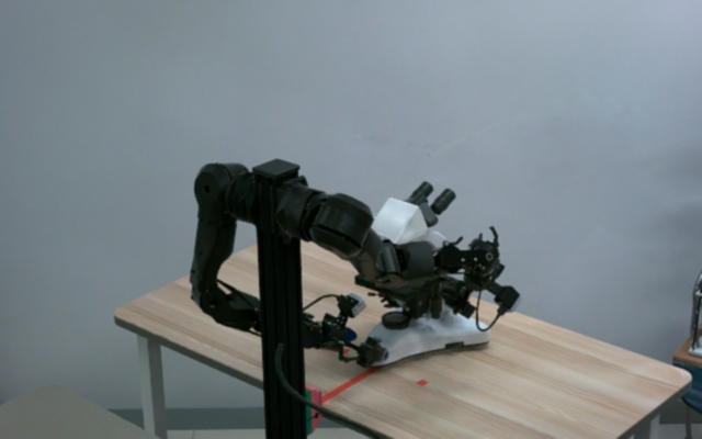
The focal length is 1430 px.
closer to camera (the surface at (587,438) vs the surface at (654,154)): the surface at (587,438)
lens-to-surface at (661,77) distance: 12.4 feet
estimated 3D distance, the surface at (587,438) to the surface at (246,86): 4.8 feet
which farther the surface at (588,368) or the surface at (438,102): the surface at (438,102)
